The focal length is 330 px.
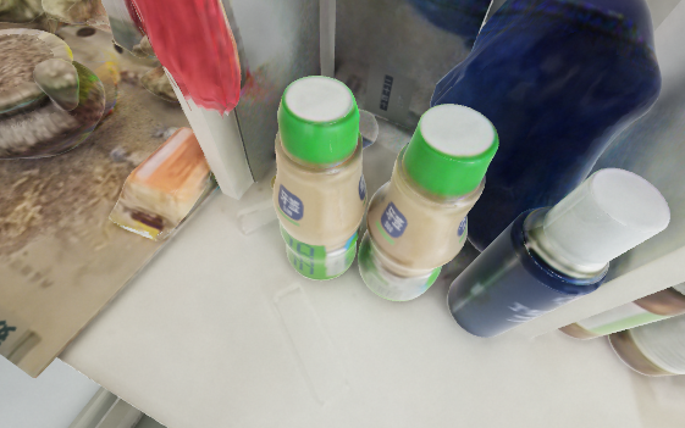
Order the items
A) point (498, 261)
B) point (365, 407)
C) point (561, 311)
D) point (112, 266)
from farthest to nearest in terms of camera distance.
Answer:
1. point (112, 266)
2. point (365, 407)
3. point (561, 311)
4. point (498, 261)

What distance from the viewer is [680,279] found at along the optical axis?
0.466ft

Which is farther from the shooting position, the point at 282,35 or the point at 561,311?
the point at 282,35

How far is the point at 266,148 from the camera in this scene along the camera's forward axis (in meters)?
0.313

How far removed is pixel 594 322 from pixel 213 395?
27.4 centimetres

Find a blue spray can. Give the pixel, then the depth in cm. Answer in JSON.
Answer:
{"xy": [506, 298], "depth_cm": 19.2}

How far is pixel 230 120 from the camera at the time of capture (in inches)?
9.91

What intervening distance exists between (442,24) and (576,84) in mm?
146

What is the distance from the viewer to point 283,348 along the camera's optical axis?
0.817ft

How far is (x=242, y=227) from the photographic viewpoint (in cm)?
29.9

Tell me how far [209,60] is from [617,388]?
13.77 inches

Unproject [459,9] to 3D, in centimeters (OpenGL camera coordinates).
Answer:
(9.4, 16.4, -25.2)

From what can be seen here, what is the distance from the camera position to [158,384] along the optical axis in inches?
9.25

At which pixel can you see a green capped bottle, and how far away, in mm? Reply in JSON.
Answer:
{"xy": [424, 239], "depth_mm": 181}

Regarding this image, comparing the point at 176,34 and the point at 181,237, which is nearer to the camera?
the point at 176,34

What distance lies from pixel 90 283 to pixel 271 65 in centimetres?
21.9

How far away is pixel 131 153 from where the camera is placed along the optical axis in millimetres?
325

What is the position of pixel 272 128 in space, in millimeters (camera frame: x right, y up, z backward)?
(-64, 80, -306)

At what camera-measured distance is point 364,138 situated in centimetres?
33.1
